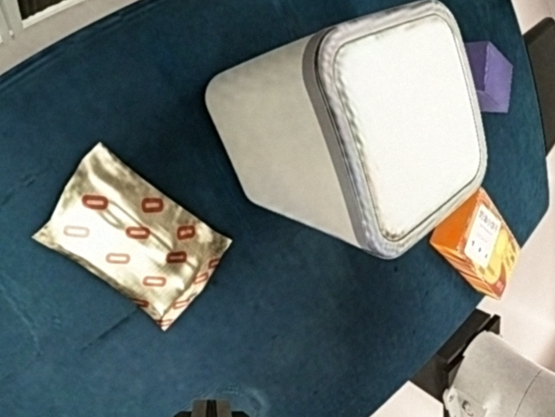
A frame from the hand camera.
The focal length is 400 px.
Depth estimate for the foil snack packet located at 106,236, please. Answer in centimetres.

29.4

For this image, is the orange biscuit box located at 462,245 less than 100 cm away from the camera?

Yes

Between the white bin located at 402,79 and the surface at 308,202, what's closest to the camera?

white bin located at 402,79

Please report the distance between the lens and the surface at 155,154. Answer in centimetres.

32.0

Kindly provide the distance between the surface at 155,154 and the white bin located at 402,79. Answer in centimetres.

20.3

